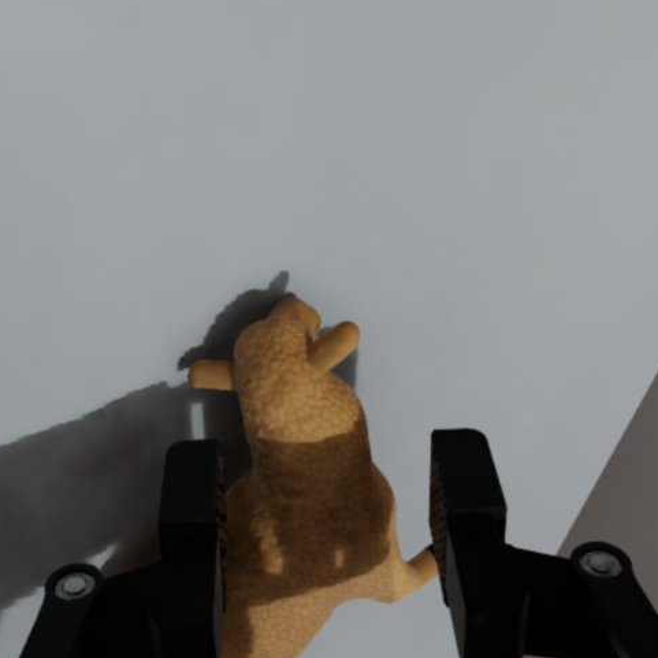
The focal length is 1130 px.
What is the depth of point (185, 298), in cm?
17.9
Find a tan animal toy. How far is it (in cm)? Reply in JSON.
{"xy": [301, 439], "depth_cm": 17.1}
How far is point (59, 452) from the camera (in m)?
0.18
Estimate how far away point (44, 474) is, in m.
0.18
